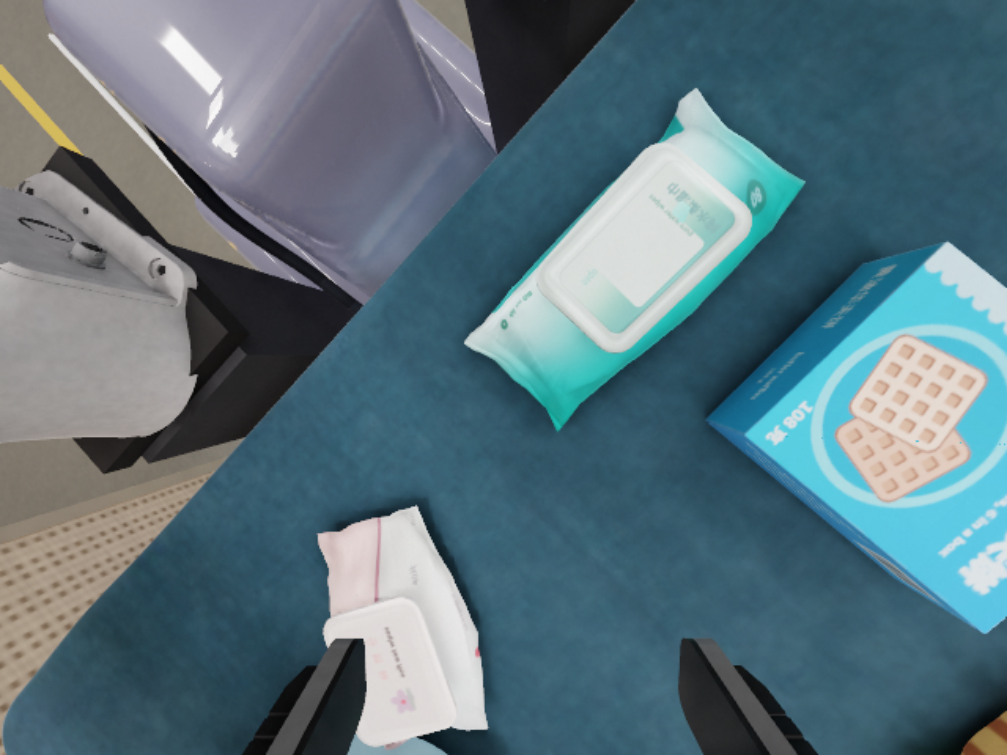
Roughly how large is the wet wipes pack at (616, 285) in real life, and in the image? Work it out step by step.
Actual size ≈ 19.8 cm
Opposite edges: (525, 387), (747, 141)
Size in pixels = √((747 − 525)² + (387 − 141)²) = 331 px
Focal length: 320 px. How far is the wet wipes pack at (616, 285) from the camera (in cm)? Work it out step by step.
Depth = focal length × actual size ÷ size in pixels = 320 × 19.8 ÷ 331 = 19.1 cm
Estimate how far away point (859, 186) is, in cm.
20.6
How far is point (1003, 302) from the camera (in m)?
0.162
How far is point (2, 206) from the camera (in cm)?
21.2
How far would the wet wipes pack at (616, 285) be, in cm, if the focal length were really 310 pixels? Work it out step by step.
Depth = focal length × actual size ÷ size in pixels = 310 × 19.8 ÷ 331 = 18.5 cm
